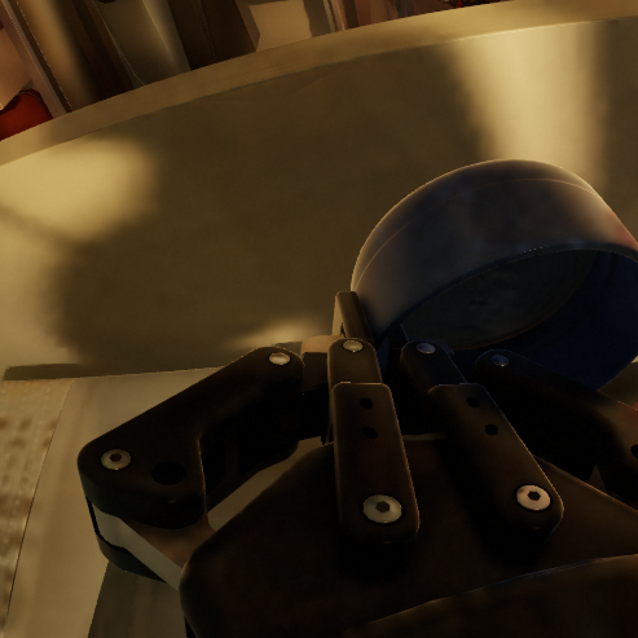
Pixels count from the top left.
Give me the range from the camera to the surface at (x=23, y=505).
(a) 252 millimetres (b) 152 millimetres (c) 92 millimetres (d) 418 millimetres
a
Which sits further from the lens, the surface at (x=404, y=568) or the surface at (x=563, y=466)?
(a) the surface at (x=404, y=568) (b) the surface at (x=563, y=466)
b
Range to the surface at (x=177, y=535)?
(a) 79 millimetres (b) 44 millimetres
a
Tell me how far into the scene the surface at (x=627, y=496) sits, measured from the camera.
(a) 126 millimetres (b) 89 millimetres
b
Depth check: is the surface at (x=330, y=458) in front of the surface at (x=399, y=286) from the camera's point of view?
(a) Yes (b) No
a
